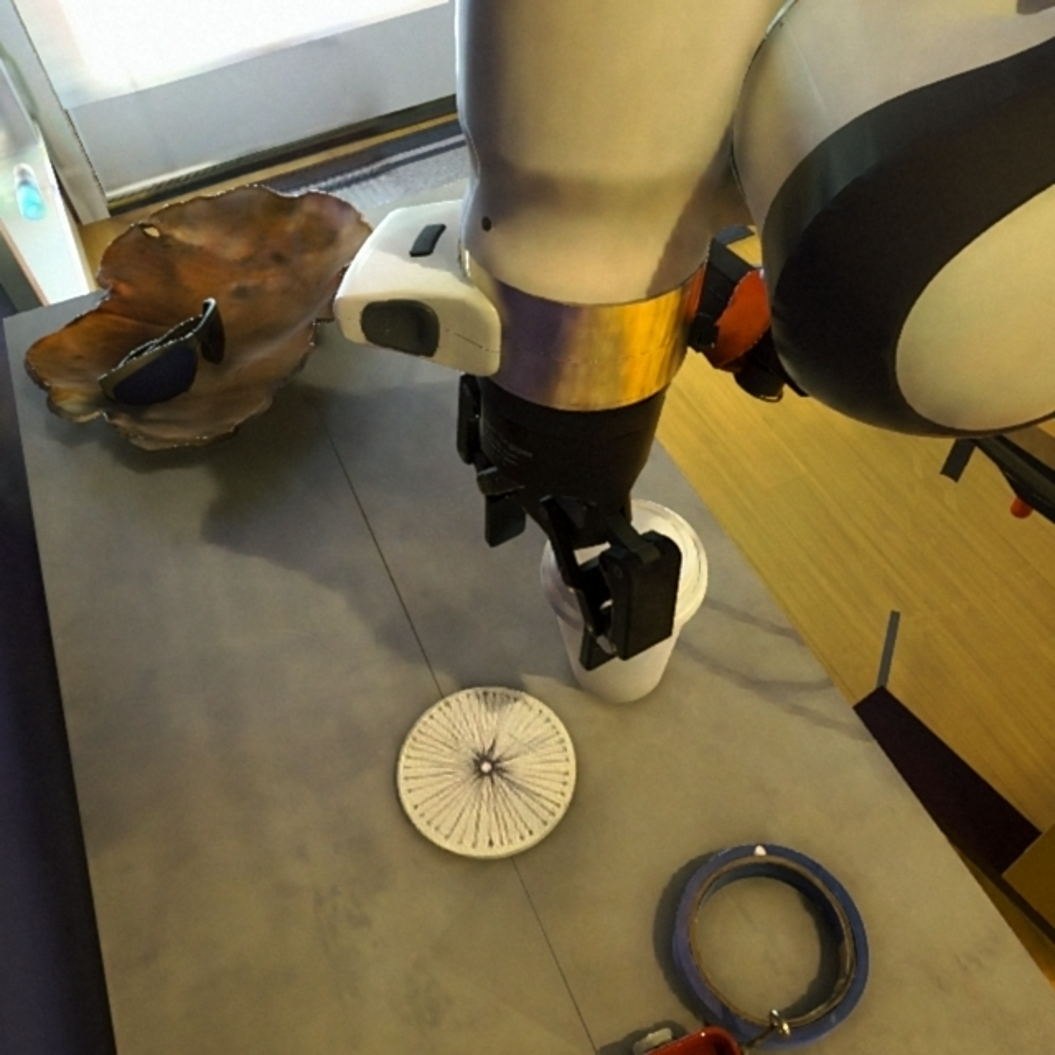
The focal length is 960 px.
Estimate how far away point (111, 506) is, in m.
0.706
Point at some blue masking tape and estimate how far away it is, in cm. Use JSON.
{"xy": [684, 948], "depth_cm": 48.1}
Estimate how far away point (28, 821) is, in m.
0.569
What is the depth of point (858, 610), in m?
1.490
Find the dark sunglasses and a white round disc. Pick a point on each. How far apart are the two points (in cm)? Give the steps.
Dark sunglasses: pixel (154, 361), depth ≈ 70.9 cm
White round disc: pixel (485, 750), depth ≈ 56.7 cm
Offset in the image plane ≈ 35.6 cm
Depth offset = 70.9 - 56.7 = 14.2 cm
Total distance = sqrt(offset in the image plane^2 + depth offset^2) = sqrt(35.6^2 + 14.2^2) = 38.3 cm
